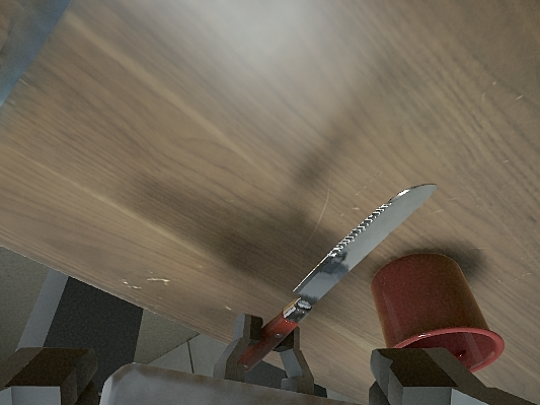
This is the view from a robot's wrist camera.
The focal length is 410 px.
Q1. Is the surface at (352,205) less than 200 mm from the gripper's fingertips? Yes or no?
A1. no

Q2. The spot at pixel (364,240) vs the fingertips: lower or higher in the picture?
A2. higher

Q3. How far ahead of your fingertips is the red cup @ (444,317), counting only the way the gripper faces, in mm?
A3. 215 mm

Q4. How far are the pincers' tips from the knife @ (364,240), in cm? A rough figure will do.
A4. 14 cm

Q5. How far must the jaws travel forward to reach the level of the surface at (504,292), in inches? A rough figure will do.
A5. 12 in

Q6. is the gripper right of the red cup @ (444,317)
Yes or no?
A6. no

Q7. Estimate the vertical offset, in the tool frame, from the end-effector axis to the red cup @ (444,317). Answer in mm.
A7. 75 mm down

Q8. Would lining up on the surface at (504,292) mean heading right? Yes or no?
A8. yes

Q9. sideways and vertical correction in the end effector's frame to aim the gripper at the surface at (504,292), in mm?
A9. 264 mm right; 89 mm down

